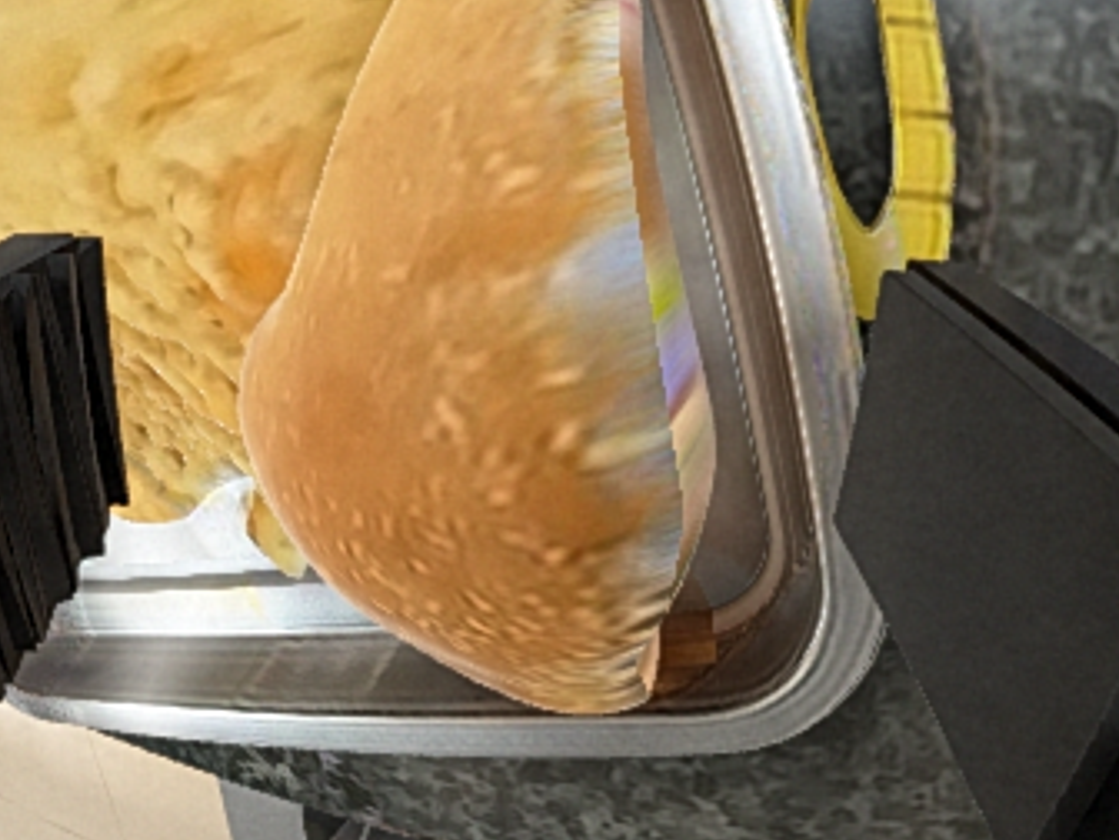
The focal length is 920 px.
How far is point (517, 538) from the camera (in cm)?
12.2
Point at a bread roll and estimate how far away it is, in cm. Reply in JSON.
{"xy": [487, 138], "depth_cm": 11.8}
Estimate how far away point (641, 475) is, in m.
0.12
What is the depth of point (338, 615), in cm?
22.3
